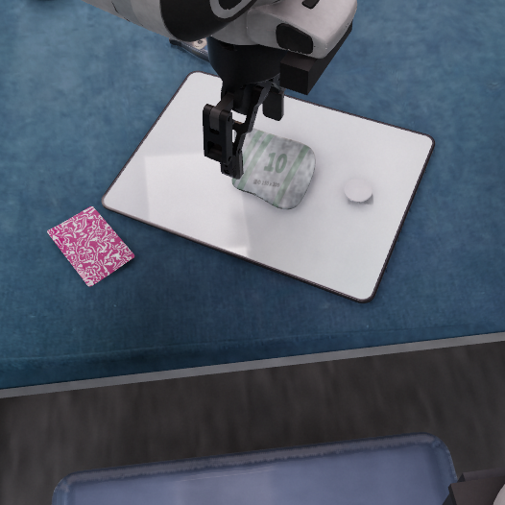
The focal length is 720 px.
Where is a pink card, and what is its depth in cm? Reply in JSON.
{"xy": [88, 240], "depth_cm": 73.2}
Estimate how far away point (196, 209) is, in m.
0.744
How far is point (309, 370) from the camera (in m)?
1.441
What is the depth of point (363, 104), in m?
0.822
